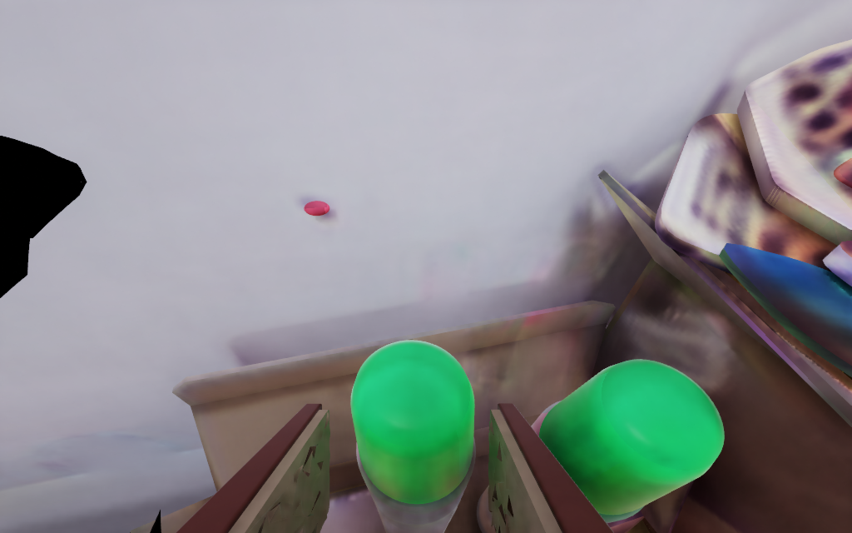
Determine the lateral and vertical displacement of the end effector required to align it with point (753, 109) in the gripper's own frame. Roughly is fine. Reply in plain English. The sideways and vertical offset from the gripper's axis to point (753, 109) is 9 cm right and 8 cm up.
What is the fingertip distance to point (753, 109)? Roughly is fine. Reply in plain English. About 12 cm from point (753, 109).
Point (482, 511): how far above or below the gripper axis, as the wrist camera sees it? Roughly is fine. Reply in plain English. It's 6 cm down.
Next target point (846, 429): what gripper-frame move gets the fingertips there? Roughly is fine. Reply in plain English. That's 10 cm right, 0 cm up and 1 cm forward.
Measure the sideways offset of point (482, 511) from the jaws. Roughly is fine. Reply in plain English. 3 cm right, more or less.
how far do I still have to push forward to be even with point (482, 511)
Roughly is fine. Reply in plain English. Close to 7 cm.
